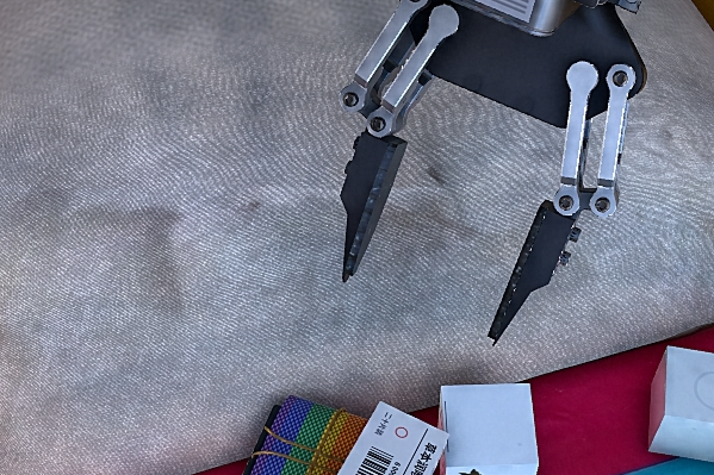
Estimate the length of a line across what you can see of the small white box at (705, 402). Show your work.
Physical size: about 5.1 cm
Opposite edges: (696, 459), (713, 353)
Apparent size = sqrt((713 - 696)^2 + (459 - 353)^2) = 107 px
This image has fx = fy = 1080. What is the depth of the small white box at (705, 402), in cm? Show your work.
Distance from the camera = focal length * physical size / apparent size = 1080 * 5.1 / 107 = 51.5 cm
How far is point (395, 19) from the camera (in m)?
0.377
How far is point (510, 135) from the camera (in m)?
0.548
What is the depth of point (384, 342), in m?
0.505
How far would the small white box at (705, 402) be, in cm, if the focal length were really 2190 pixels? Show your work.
Distance from the camera = focal length * physical size / apparent size = 2190 * 5.1 / 107 = 104.4 cm
